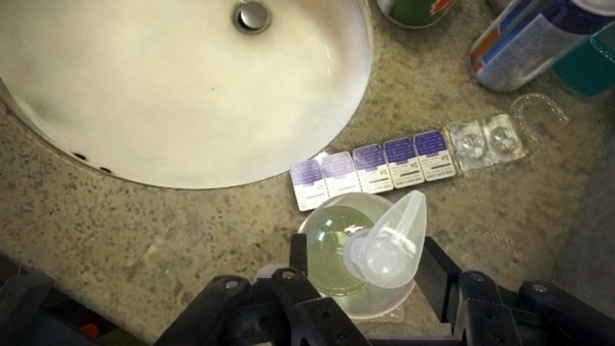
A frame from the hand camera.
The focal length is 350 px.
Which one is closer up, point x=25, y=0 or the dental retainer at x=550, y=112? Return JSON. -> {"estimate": "dental retainer at x=550, y=112"}
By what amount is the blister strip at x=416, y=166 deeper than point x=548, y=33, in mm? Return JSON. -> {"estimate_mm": 60}
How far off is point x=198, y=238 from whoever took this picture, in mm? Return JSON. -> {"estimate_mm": 308}
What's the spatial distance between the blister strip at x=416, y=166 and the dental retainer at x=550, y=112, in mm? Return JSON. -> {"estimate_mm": 146}
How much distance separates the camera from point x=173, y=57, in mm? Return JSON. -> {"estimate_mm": 492}
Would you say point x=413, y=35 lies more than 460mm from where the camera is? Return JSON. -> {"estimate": false}
